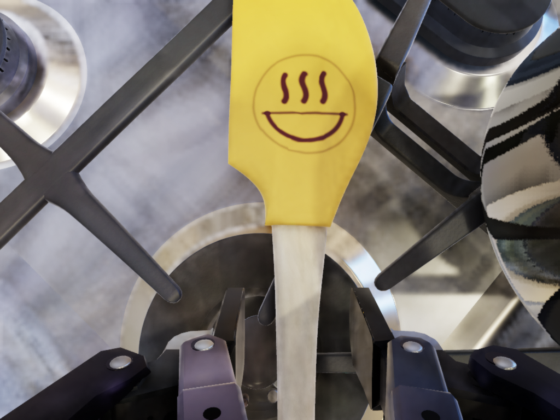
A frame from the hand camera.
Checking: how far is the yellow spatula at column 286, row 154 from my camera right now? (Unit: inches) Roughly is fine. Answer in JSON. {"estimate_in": 6}
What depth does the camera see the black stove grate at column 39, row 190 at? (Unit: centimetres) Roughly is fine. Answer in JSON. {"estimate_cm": 17}
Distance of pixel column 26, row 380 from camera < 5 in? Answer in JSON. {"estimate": false}
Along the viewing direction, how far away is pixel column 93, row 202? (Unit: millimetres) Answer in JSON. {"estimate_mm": 170}
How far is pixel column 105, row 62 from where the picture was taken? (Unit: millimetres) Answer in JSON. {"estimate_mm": 261}
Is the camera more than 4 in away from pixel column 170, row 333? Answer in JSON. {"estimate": true}
